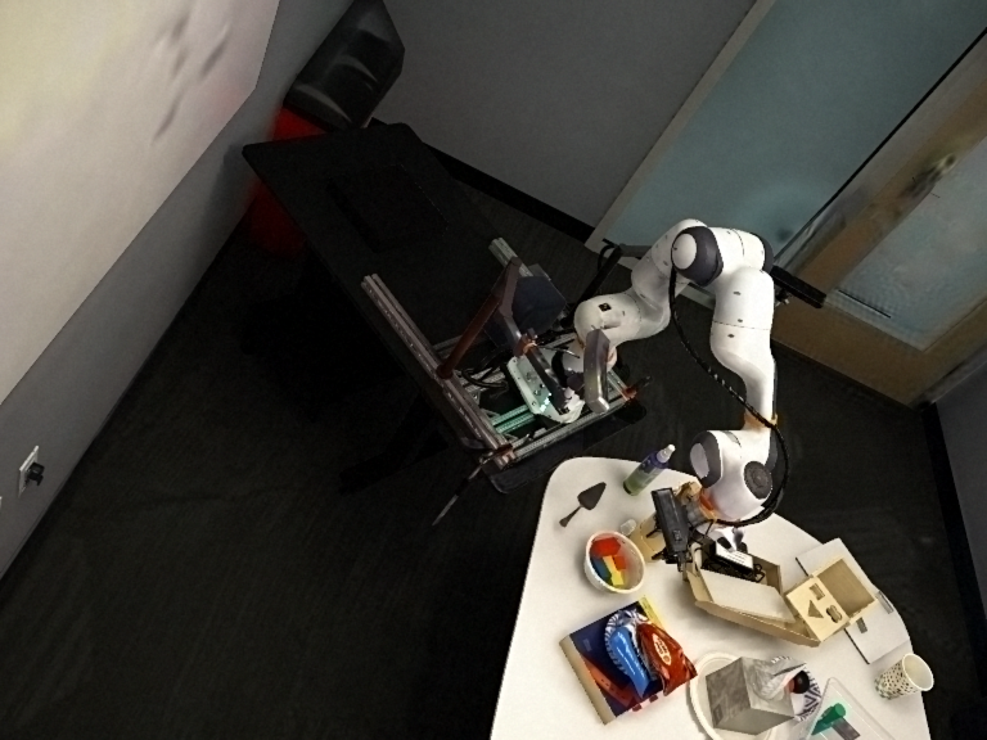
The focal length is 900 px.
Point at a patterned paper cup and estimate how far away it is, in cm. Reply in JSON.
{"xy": [915, 678], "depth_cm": 217.3}
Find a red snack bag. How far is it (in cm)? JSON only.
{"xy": [665, 650], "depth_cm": 182.8}
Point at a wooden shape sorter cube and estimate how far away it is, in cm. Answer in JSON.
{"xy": [816, 591], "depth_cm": 214.5}
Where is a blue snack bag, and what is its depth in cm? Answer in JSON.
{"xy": [623, 641], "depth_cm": 179.9}
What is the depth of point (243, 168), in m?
2.849
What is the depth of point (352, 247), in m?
2.363
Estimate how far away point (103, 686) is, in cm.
219.9
